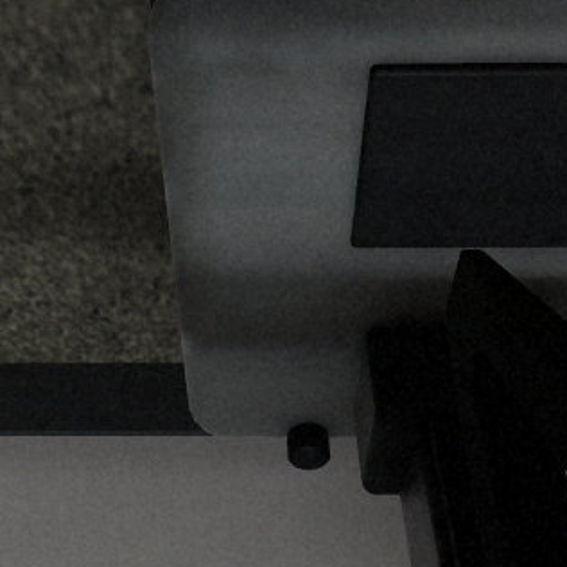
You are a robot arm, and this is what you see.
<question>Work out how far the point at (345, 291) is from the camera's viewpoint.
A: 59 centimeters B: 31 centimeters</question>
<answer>A</answer>
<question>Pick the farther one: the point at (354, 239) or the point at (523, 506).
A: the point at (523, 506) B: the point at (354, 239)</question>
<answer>B</answer>
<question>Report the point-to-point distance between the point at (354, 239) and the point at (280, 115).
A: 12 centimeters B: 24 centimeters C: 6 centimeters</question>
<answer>A</answer>
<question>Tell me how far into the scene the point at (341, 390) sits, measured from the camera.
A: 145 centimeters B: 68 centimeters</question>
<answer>B</answer>
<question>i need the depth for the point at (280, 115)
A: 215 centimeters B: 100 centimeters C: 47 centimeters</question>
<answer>C</answer>
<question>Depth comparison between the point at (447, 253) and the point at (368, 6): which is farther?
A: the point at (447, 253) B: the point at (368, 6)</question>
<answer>A</answer>
